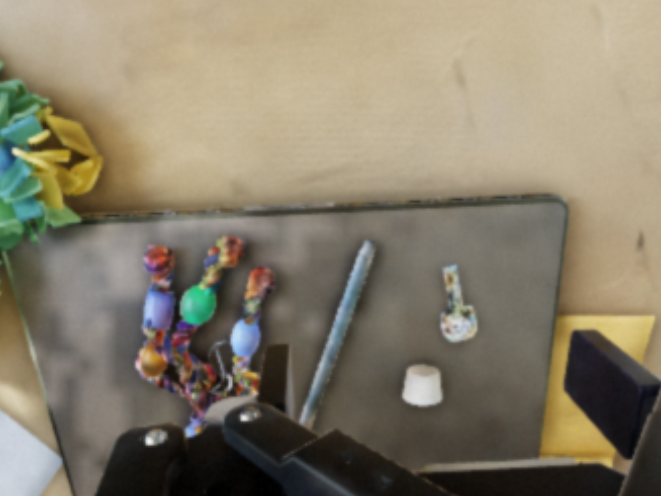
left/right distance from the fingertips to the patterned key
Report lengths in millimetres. 61 mm right
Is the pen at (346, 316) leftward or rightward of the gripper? left
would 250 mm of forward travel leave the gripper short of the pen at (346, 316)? no
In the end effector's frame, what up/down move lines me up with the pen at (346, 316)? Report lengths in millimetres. 52 mm down
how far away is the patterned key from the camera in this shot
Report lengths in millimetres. 359 mm
